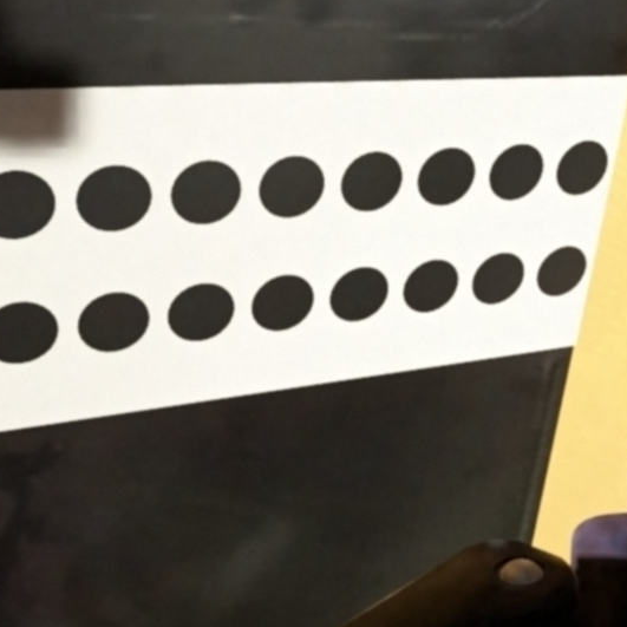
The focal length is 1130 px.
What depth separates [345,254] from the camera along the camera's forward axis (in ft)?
1.14

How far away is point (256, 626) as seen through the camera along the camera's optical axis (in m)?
0.42

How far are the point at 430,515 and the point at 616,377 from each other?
0.734 feet

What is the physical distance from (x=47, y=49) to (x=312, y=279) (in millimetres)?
105

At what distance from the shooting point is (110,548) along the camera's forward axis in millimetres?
375

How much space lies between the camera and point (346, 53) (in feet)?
1.02

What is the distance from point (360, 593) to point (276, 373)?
4.36 inches

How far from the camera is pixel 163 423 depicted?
0.36 metres

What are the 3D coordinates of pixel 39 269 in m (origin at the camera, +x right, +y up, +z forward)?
(-0.072, 0.012, 0.316)

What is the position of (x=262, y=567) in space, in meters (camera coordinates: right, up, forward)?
(-0.016, -0.087, 0.403)

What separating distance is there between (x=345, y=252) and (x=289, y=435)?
0.07 metres

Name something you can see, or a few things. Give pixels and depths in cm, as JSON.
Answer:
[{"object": "shoe box", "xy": [269, 242], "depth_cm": 33.6}]

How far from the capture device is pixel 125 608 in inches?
15.37

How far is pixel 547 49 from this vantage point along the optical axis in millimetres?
333

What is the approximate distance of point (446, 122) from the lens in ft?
1.10
